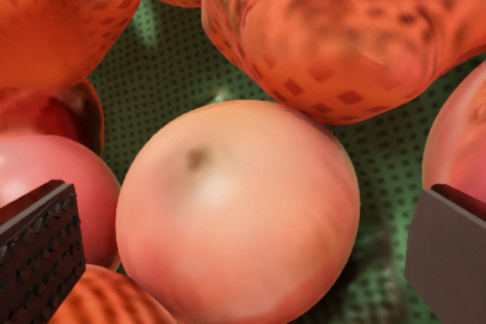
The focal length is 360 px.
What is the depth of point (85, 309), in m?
0.09
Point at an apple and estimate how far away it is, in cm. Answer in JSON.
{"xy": [261, 171], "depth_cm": 9.4}
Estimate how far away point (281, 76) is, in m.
0.10
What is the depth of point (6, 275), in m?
0.06
